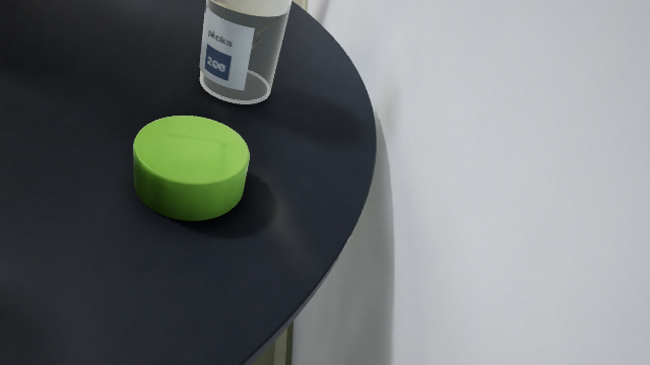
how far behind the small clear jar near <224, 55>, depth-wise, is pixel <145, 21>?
7.2 centimetres
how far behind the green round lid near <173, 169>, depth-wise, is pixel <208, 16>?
6.4 centimetres
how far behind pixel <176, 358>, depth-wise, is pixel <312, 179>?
8.9 centimetres
